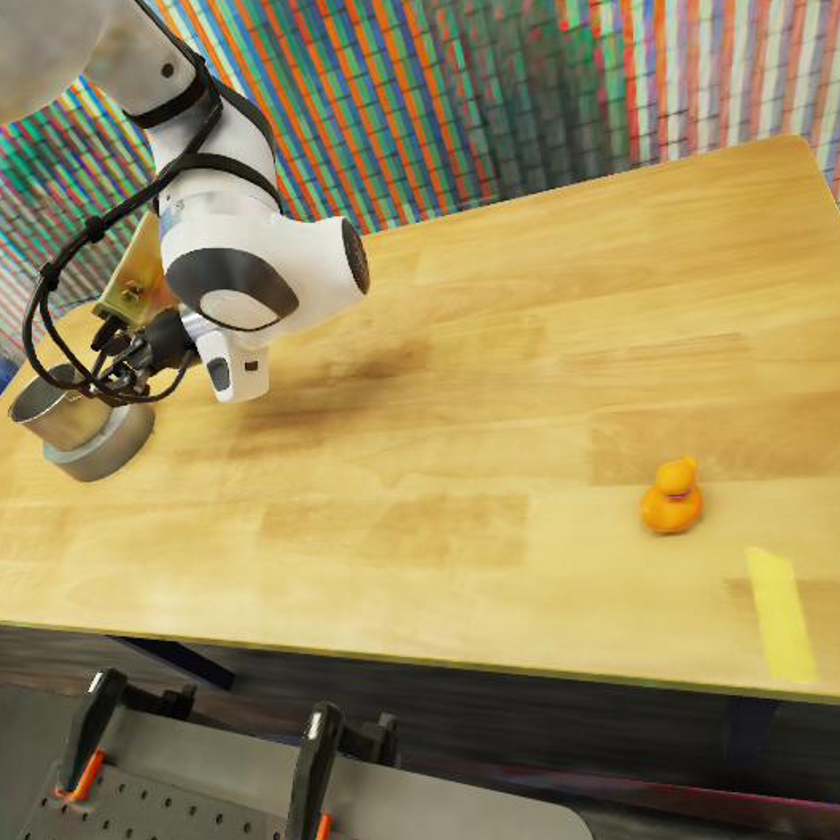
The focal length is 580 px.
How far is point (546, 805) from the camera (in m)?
0.36
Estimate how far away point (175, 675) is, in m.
1.40
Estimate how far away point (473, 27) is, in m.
0.83
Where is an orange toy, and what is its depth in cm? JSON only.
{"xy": [673, 503], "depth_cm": 41.6}
